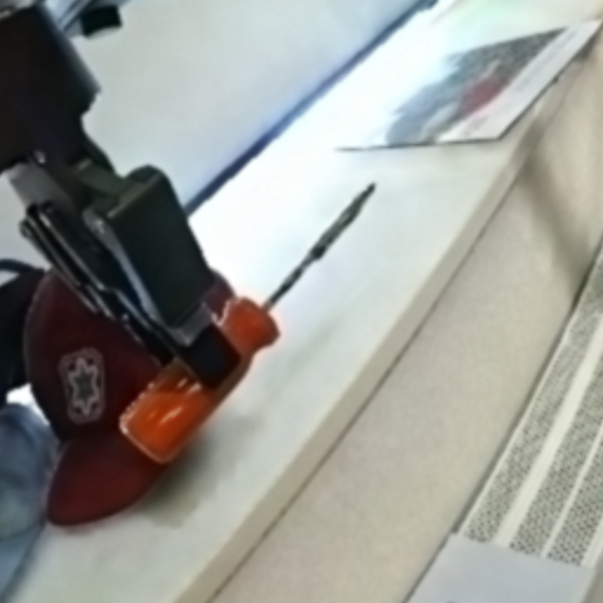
Which one's further back, the orange screwdriver near (163, 436) or the printed paper near (455, 97)? Answer: The printed paper.
For my depth test, please say which of pixel (239, 5) and pixel (359, 269) is the farther object. Answer: Pixel (239, 5).
Depth of pixel (333, 274) from the viewer? Answer: Approx. 49.6 cm.
How far is pixel (154, 121) from me, looking through this camera? Answer: Approx. 71.9 cm.
between pixel (151, 213) and pixel (422, 380) which is further from camera Answer: Pixel (422, 380).
